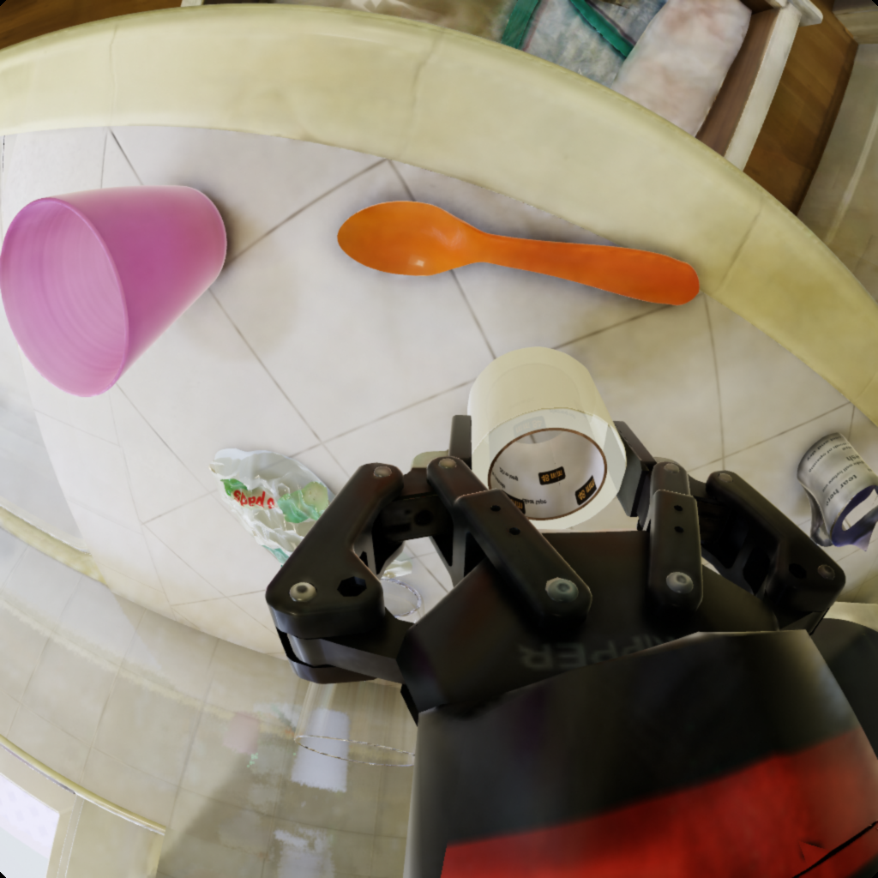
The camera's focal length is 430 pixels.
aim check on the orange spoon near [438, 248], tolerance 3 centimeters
no
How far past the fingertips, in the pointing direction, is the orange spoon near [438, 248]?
2.5 centimeters
